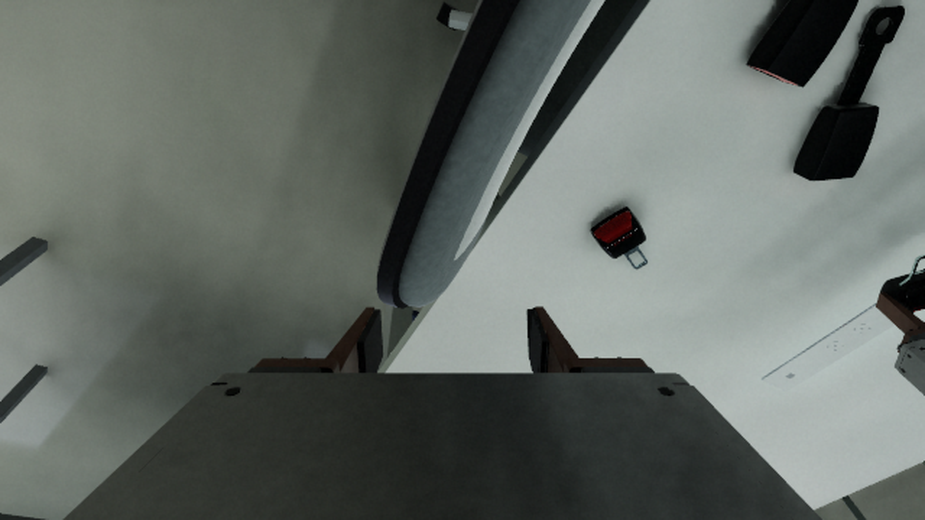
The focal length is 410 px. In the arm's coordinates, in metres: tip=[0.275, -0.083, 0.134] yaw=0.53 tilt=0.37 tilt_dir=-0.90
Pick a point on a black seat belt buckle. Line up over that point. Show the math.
Black seat belt buckle: pixel (778, 51)
Going straight down, the gripper lands at: (450, 242)
Error right in the image ≈ 0.295 m
Error up in the image ≈ 0.081 m
Image right, in the arm's axes = (cos(yaw), sin(yaw)) = (cos(0.53), sin(0.53)) = (0.863, 0.506)
Image up, in the arm's axes = (-sin(yaw), cos(yaw)) = (-0.506, 0.863)
Move = error right × image right + error up × image up = 0.295 × (0.863, 0.506) + 0.081 × (-0.506, 0.863) = (0.214, 0.219) m
Goal = tip + move = (0.275, -0.083) + (0.214, 0.219) = (0.489, 0.136) m
Distance to move = √(0.214² + 0.219²) = 0.306 m
Already lined up (within 0.02 m)? 0.306 ≥ 0.02, so no
